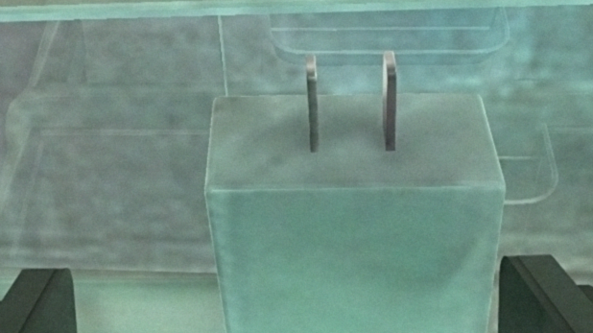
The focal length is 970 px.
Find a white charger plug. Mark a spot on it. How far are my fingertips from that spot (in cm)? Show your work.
Where the fingertips would meet: pixel (286, 320), depth ~ 15.1 cm
White charger plug: pixel (404, 196), depth ~ 15.2 cm
Forward = object depth - fingertip depth = 15.2 - 15.1 = 0.1 cm
Right of the fingertips ~ 1.9 cm
Down from the fingertips ~ -1.9 cm
Distance = sqrt(forward**2 + right**2 + down**2) = sqrt(0.1**2 + 1.9**2 + (-1.9)**2) = 2.7 cm
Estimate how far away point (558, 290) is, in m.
0.131
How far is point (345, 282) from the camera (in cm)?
16.5
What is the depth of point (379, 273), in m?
0.164
